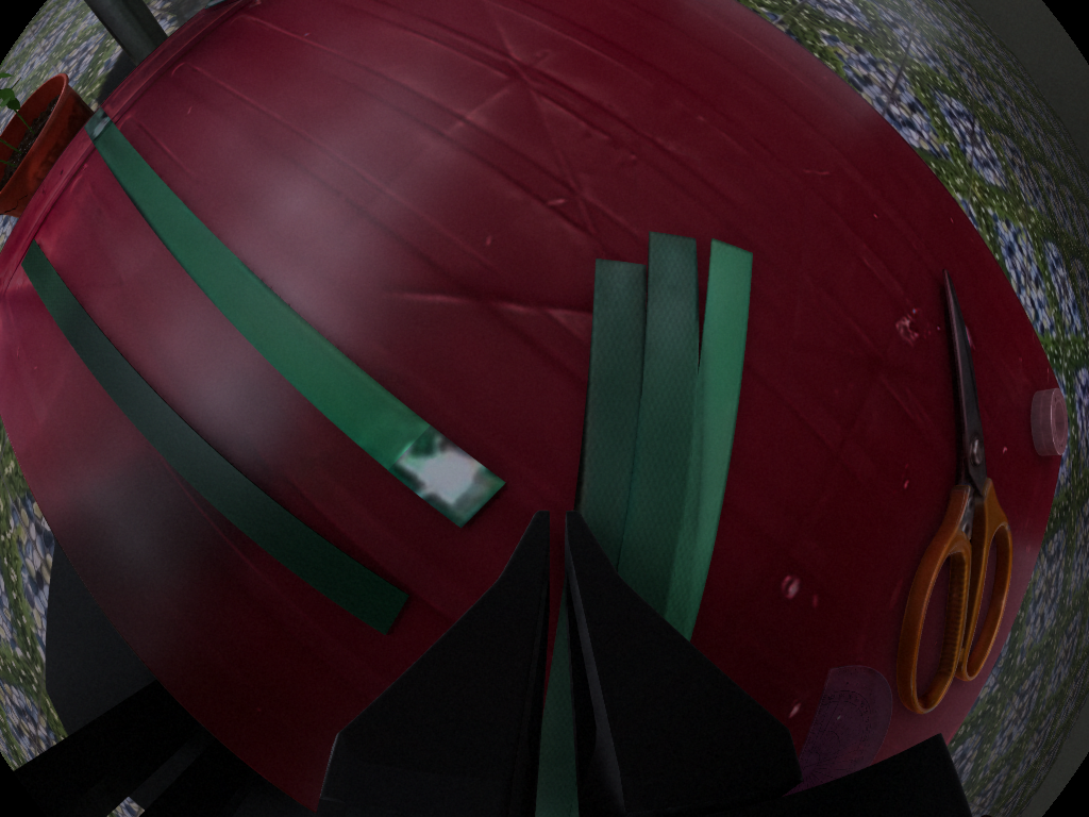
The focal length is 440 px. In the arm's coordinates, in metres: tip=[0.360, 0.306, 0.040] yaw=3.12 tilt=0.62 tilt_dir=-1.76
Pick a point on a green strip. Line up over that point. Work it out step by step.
Green strip: at (612, 402)
Where the gripper would land: (551, 520)
Error right in the image ≈ 0.017 m
Error up in the image ≈ 0.033 m
Image right, in the arm's axes = (cos(yaw), sin(yaw)) = (cos(3.12), sin(3.12)) = (-1.000, 0.022)
Image up, in the arm's axes = (-sin(yaw), cos(yaw)) = (-0.022, -1.000)
Move = error right × image right + error up × image up = 0.017 × (-1.000, 0.022) + 0.033 × (-0.022, -1.000) = (-0.018, -0.033) m
Goal = tip + move = (0.360, 0.306) + (-0.018, -0.033) = (0.342, 0.273) m
Distance to move = √((-0.018)² + (-0.033)²) = 0.038 m
Lined up before the move (within 0.02 m)? 0.038 ≥ 0.02, so no
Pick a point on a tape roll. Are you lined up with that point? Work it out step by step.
Tape roll: at (1044, 429)
Where the gripper would land: (551, 520)
Error right in the image ≈ 0.295 m
Error up in the image ≈ 0.020 m
Image right, in the arm's axes = (cos(yaw), sin(yaw)) = (cos(3.12), sin(3.12)) = (-1.000, 0.022)
Image up, in the arm's axes = (-sin(yaw), cos(yaw)) = (-0.022, -1.000)
Move = error right × image right + error up × image up = 0.295 × (-1.000, 0.022) + 0.020 × (-0.022, -1.000) = (-0.295, -0.014) m
Goal = tip + move = (0.360, 0.306) + (-0.295, -0.014) = (0.065, 0.292) m
Distance to move = √((-0.295)² + (-0.014)²) = 0.295 m
Lined up (within 0.02 m)? 0.295 ≥ 0.02, so no
